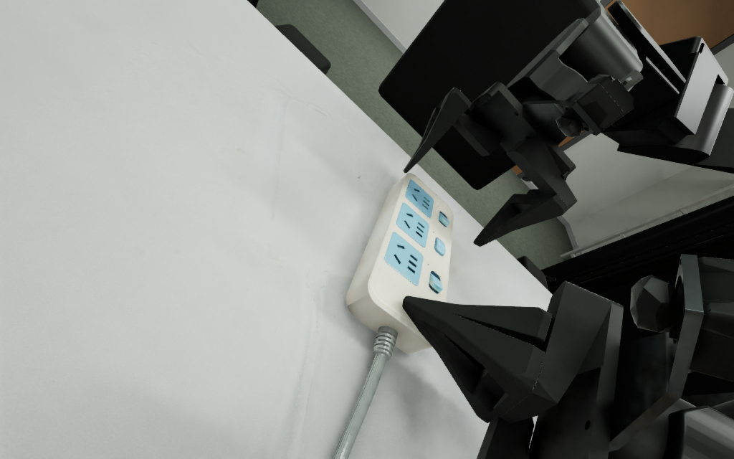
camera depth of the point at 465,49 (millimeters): 669
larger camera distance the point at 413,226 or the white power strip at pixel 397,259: point at 413,226
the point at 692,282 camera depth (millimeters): 79
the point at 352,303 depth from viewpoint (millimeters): 186
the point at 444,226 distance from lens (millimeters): 274
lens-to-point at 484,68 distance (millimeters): 679
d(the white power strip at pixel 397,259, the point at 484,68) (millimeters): 681
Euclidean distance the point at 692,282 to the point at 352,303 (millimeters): 152
